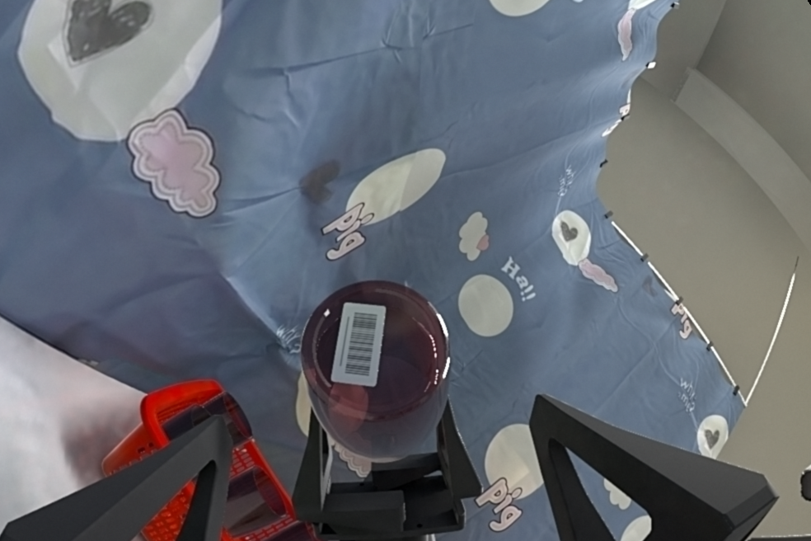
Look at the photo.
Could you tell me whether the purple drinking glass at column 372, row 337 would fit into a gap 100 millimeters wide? yes
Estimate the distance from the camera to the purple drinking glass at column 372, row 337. approximately 128 millimeters
